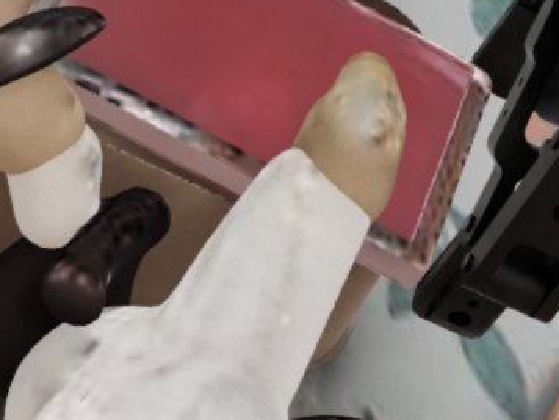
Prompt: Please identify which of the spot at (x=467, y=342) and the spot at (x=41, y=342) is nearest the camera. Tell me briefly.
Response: The spot at (x=41, y=342), it seems.

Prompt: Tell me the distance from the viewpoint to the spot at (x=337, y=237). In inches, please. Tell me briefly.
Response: Around 22.1 in.

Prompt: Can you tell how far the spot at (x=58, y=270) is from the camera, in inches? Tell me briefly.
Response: Maybe 21.5 in.

